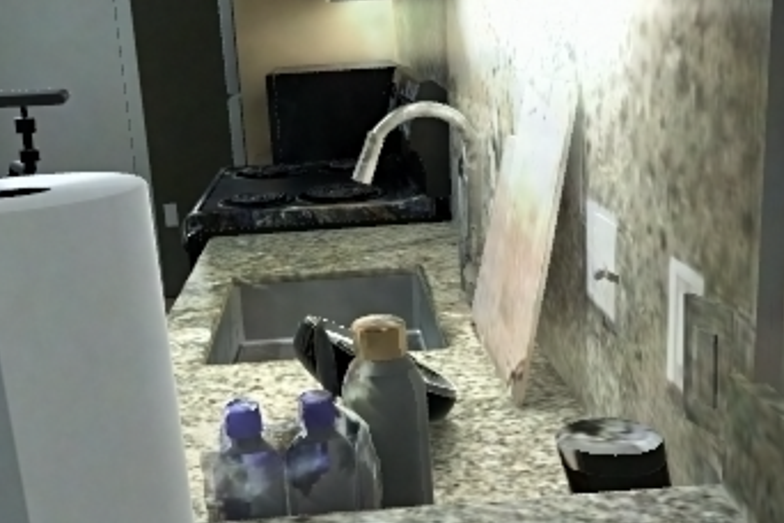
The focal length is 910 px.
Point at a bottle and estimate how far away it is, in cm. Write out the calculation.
Position in the image: (370, 386)
Endpoints: (355, 414), (426, 407)
Span in the image = sqrt((426 - 355)**2 + (414 - 407)**2) = 71 px
Real span ~ 6.1 cm
Distance from the camera = focal length * real span / span in the image = 910 * 6.1 / 71 = 78.2 cm
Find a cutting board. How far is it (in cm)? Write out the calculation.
Position in the image: (546, 108)
Endpoints: (501, 378), (553, 80)
Span in the image = sqrt((553 - 501)**2 + (378 - 80)**2) = 303 px
Real span ~ 40.1 cm
Distance from the camera = focal length * real span / span in the image = 910 * 40.1 / 303 = 120.4 cm
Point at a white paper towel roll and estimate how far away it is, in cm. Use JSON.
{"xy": [65, 427], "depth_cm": 50.7}
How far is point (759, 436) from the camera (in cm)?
63.8
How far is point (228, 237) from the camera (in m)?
2.240
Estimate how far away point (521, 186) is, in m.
1.245
